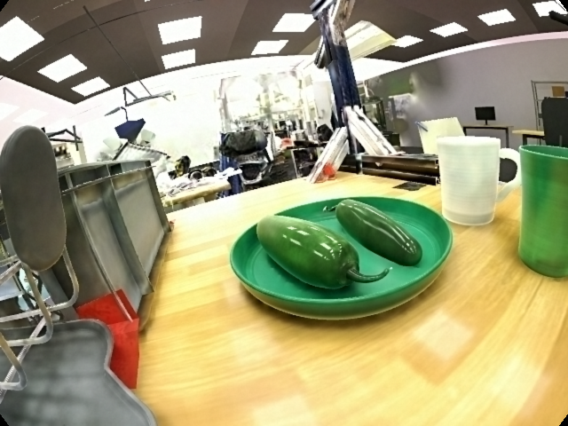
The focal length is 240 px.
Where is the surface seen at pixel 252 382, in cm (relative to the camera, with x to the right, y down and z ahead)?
(-1.5, 8.2, 9.6)

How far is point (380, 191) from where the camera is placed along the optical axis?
0.359 meters

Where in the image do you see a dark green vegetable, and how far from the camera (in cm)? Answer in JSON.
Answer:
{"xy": [379, 228], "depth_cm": 18.1}

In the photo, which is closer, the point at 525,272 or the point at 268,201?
the point at 525,272

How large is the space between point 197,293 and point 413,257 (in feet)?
0.553

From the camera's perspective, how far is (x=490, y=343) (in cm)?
7.5

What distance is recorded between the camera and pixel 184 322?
14.6 centimetres

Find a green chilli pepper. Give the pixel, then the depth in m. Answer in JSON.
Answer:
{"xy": [301, 242], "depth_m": 0.154}

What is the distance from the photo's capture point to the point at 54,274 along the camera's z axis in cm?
11.0

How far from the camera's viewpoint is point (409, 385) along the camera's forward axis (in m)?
0.075

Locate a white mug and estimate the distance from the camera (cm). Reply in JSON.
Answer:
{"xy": [480, 177], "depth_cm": 16.7}

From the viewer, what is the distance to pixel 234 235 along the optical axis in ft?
0.963

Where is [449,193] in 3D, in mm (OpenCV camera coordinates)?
(165, -19, 200)

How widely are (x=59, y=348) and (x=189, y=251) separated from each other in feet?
0.630

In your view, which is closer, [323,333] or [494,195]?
[323,333]

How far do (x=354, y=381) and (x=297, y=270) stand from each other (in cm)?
8.1

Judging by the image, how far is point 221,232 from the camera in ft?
1.035

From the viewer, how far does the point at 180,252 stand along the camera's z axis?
0.889 ft

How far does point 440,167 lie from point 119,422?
0.302 metres

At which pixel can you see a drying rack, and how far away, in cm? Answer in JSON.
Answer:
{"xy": [39, 187], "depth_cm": 6.0}

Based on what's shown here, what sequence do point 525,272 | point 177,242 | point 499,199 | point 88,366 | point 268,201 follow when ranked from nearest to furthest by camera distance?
point 88,366 < point 525,272 < point 499,199 < point 177,242 < point 268,201
